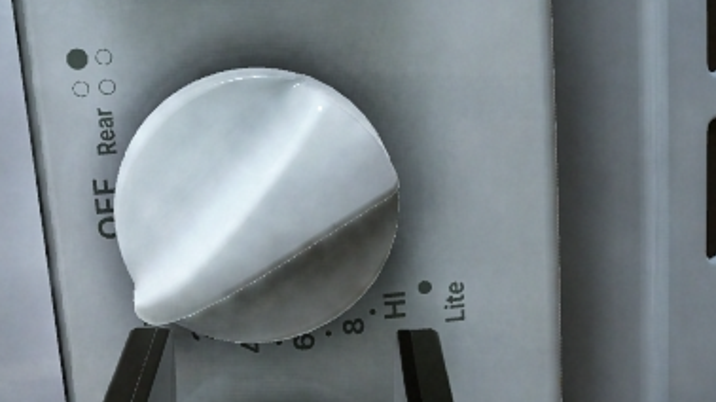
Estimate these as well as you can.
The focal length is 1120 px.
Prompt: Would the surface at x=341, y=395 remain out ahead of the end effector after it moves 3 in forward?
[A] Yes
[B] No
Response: [B] No

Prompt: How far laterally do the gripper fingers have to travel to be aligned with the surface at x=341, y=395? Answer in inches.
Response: Right: 0.4 in.

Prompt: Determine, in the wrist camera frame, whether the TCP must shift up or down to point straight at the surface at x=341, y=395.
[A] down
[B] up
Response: [A] down

